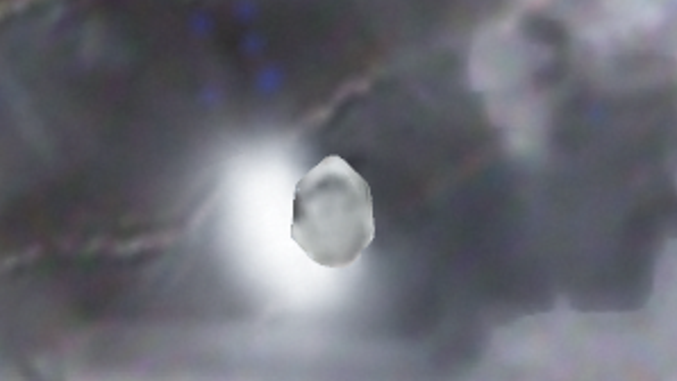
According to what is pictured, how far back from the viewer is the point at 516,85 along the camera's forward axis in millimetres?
171

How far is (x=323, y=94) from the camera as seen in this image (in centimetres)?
16.9

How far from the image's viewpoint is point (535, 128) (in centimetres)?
17.3

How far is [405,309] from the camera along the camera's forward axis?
0.179 meters

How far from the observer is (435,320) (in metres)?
0.180

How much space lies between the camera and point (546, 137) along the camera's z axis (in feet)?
0.570

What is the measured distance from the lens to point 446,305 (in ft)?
0.589

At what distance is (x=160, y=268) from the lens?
0.572ft

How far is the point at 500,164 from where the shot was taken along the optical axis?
174mm
